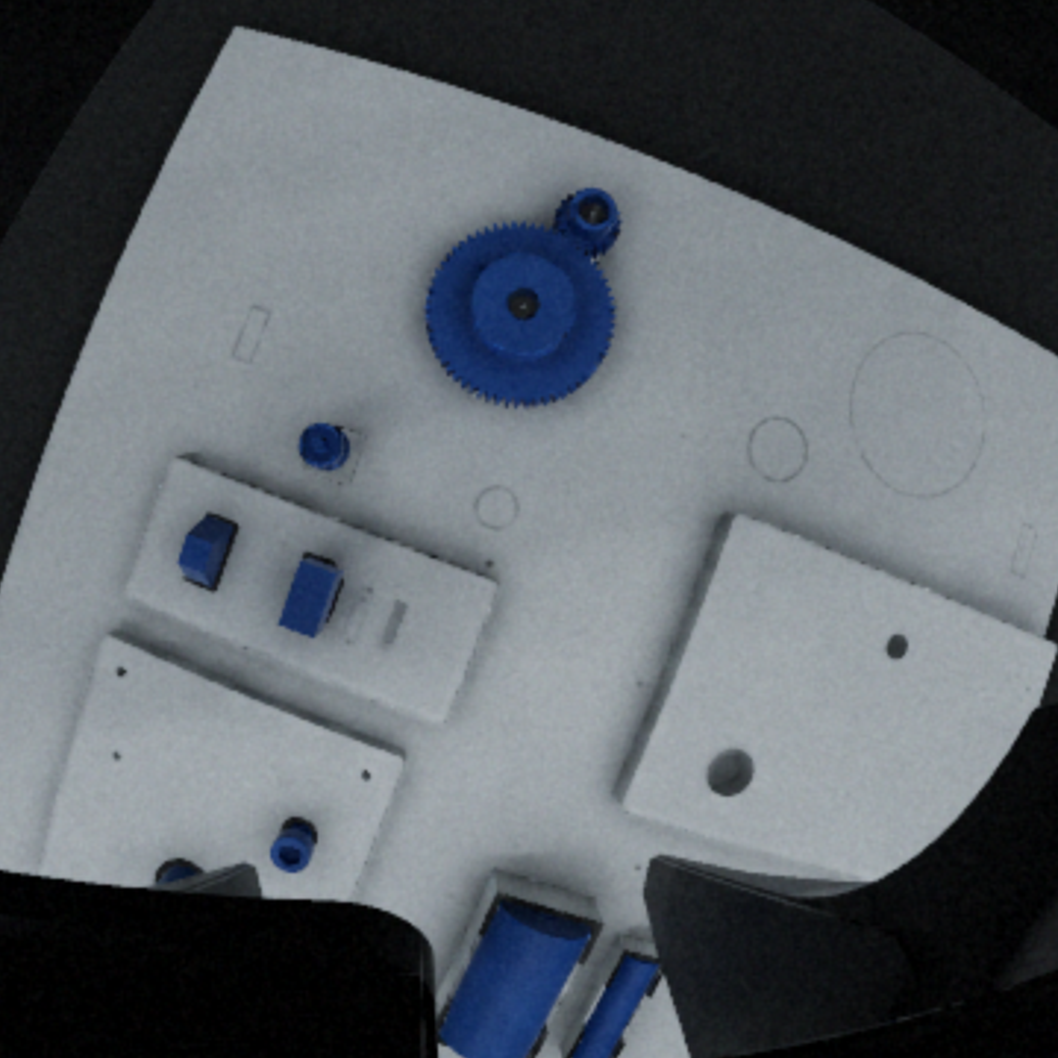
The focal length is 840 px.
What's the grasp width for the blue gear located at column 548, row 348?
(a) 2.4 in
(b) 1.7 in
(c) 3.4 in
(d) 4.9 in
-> a
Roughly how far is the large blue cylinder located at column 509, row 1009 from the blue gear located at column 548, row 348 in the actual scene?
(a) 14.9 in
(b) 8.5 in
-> b
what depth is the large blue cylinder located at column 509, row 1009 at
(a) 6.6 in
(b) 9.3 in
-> b
